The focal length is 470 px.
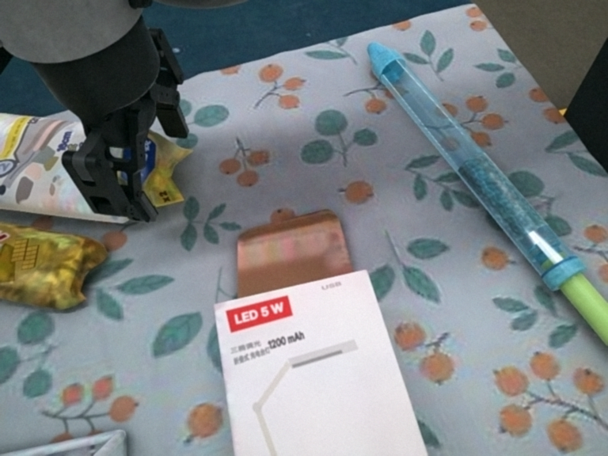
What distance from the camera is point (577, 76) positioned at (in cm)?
143.2

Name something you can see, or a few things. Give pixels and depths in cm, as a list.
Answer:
- yellow snack packet (47, 275): 38.4 cm
- desk lamp carton (313, 382): 27.1 cm

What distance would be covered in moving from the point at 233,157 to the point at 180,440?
25.7cm

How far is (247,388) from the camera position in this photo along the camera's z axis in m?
0.272

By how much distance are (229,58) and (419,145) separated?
243 mm

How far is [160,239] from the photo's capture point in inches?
16.68

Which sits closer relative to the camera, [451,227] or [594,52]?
[451,227]

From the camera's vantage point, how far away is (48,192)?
1.324ft

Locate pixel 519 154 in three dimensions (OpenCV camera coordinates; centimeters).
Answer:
(20.2, -6.8, 44.0)

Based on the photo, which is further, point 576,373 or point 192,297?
point 192,297

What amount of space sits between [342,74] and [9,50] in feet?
1.081

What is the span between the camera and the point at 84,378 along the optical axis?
36.6 centimetres

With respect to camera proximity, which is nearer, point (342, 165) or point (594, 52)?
point (342, 165)

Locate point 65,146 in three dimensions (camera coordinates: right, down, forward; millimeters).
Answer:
(-217, -74, 427)

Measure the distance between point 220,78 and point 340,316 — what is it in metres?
0.340

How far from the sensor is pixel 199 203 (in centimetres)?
44.0

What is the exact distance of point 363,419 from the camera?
25.9cm

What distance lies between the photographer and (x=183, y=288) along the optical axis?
0.398 m
